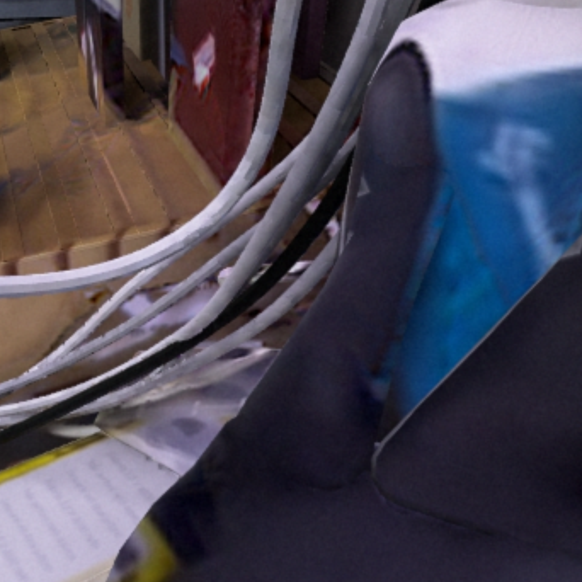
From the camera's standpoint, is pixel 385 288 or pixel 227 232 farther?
pixel 227 232

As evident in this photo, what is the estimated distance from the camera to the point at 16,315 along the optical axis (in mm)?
246

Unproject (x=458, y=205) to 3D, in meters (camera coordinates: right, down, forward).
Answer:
(0.020, -0.010, 0.105)

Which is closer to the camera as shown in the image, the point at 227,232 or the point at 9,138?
the point at 227,232

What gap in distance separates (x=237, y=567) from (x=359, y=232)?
46mm

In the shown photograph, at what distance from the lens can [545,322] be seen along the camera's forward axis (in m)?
0.09

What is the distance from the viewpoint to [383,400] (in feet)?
0.29

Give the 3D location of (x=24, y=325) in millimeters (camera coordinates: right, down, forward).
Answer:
(-88, 11, 249)

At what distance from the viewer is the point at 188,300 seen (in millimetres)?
267

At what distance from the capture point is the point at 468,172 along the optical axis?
0.10m

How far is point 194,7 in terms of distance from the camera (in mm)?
276

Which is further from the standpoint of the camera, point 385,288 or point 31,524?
point 31,524

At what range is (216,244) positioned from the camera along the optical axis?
26.0 centimetres

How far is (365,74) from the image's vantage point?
0.14 meters

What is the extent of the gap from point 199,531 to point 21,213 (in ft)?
0.69

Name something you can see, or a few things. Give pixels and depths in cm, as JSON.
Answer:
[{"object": "white yellow-edged battery", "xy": [43, 511], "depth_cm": 19.0}]

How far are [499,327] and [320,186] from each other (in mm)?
92
